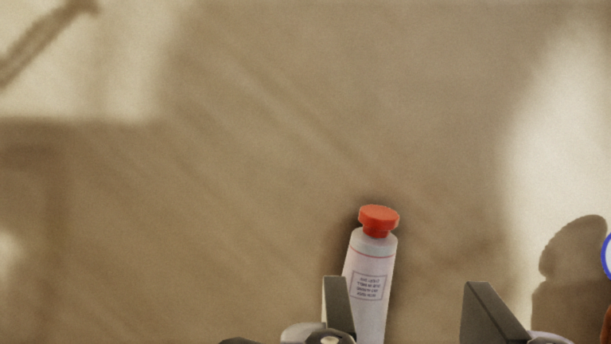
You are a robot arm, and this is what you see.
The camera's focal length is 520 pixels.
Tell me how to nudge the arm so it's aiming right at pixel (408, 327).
Right by 0.016 m, then down by 0.045 m.
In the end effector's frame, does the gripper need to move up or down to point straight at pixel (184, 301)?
Down.
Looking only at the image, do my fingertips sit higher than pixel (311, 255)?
No.
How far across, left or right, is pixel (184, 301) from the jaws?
Left by 0.088 m.
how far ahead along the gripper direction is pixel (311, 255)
0.068 m.
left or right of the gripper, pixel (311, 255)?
Left.
